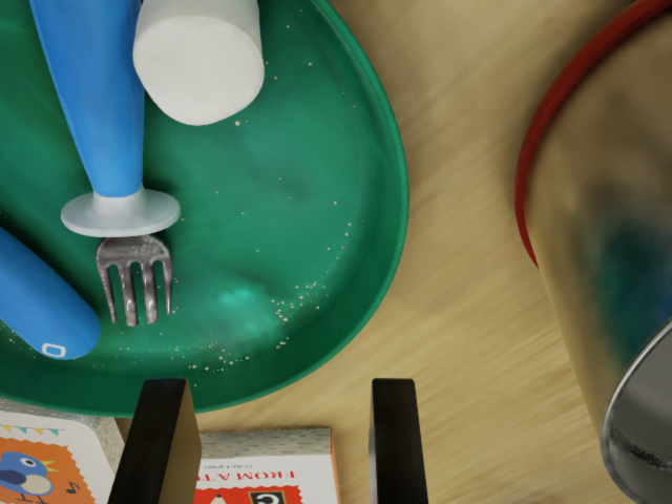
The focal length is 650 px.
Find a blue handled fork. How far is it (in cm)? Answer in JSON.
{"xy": [98, 70], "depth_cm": 14.9}
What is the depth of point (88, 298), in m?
0.224
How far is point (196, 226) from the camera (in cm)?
20.3
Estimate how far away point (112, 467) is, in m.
0.254
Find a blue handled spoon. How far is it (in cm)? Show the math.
Pixel: (33, 288)
Endpoints: (10, 328), (58, 274)
Size in pixels = sqrt((58 - 10)^2 + (328 - 274)^2) = 72 px
True size ≈ 2.3 cm
Depth = focal length * true size / size in pixels = 650 * 2.3 / 72 = 20.8 cm
